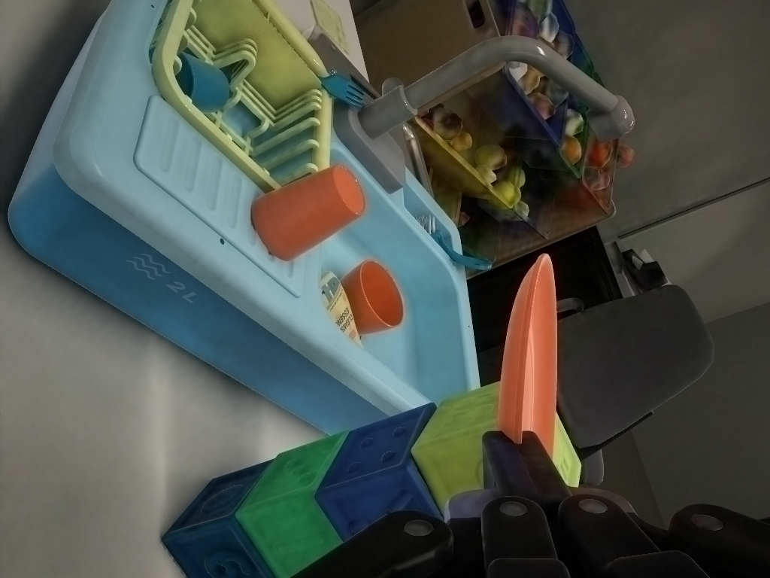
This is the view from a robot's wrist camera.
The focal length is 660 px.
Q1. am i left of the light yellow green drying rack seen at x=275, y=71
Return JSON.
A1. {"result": false}

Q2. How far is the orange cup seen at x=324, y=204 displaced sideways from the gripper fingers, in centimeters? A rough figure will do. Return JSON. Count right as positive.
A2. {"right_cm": -6}

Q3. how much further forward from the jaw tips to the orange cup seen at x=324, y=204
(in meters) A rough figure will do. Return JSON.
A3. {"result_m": 0.19}

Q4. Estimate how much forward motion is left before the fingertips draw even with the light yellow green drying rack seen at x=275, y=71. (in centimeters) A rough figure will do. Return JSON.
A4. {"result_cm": 36}

